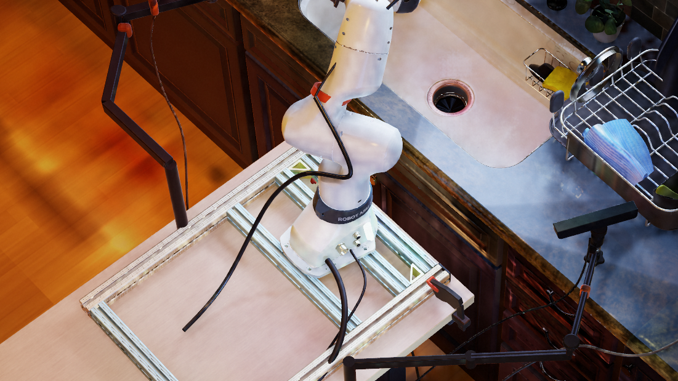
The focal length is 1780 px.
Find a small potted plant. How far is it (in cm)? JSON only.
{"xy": [603, 29], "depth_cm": 410.3}
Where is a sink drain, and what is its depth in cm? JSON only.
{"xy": [444, 98], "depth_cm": 445.3}
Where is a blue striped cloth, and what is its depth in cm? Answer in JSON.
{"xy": [608, 138], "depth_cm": 382.6}
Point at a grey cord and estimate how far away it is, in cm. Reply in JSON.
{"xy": [641, 355], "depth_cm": 372.8}
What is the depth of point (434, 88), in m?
4.42
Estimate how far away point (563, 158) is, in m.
4.00
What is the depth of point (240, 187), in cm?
405.0
